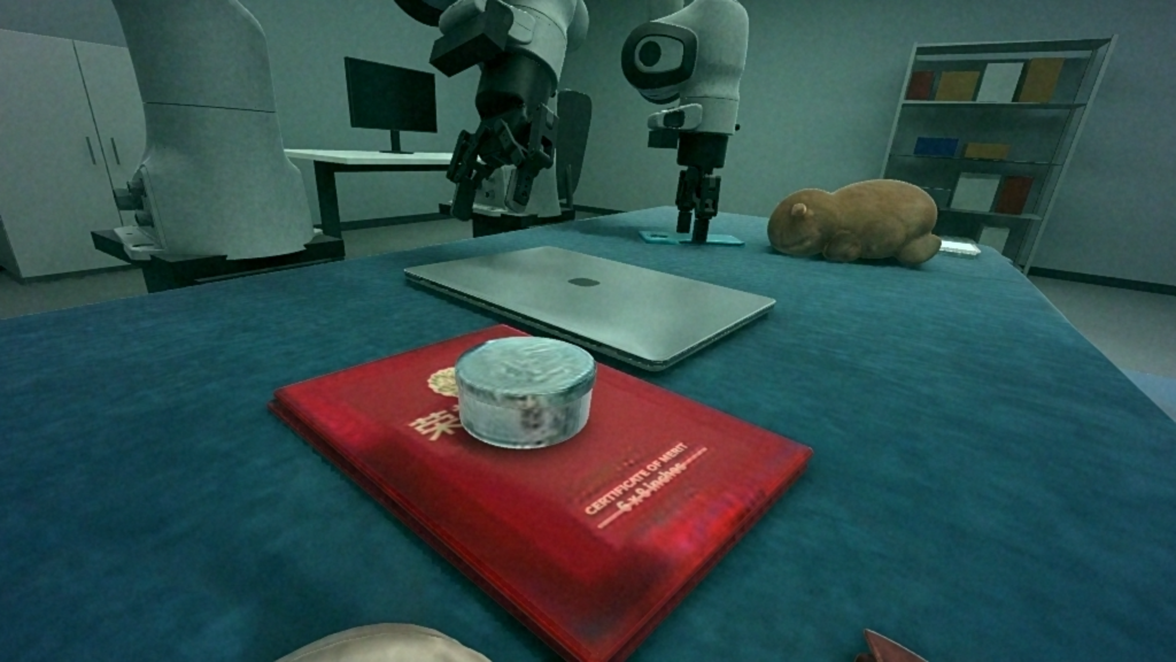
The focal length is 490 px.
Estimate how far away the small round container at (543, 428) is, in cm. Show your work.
Real size ≈ 5.9 cm
Opposite edges: (460, 418), (587, 418)
Size in the image = 587 - 460 = 127 px
Depth = focal length × real size / size in the image = 490 × 5.9 / 127 = 22.8 cm
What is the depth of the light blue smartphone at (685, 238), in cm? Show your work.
Real size ≈ 16.6 cm
Opposite edges: (639, 237), (742, 241)
Size in the image = √((742 - 639)² + (241 - 237)²) = 103 px
Depth = focal length × real size / size in the image = 490 × 16.6 / 103 = 79.0 cm
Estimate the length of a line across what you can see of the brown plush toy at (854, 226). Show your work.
Real size ≈ 12.0 cm
Opposite edges: (853, 259), (856, 182)
Size in the image = √((856 - 853)² + (259 - 182)²) = 77 px
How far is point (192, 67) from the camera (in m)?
0.44
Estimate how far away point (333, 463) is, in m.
0.22
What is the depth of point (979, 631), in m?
0.16
